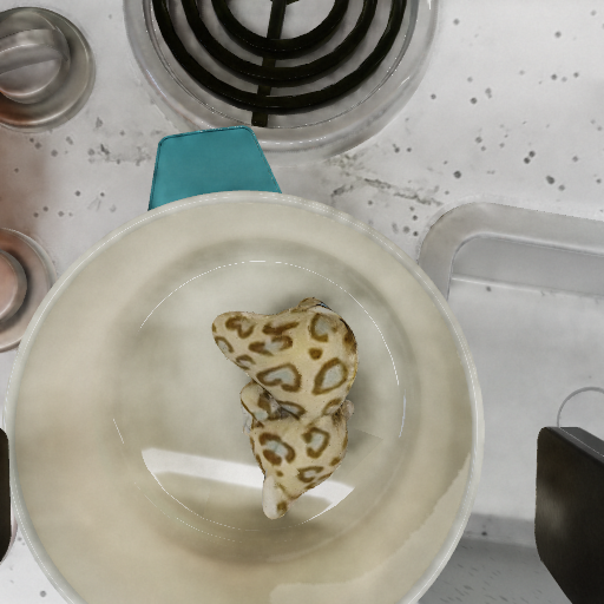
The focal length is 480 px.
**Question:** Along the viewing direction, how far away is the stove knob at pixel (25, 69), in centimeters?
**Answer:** Roughly 19.5 cm from the viewpoint.

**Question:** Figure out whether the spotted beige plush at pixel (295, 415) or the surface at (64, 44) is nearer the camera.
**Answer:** The spotted beige plush at pixel (295, 415) is nearer.

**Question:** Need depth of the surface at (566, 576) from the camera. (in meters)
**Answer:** Maybe 0.068 m.

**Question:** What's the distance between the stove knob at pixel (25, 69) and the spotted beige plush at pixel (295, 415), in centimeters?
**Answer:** Best guess: 17.6 cm.

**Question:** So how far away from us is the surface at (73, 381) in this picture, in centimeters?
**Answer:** It's roughly 15.3 cm from the lens.

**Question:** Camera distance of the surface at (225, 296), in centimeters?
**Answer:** Estimated at 18.1 cm.

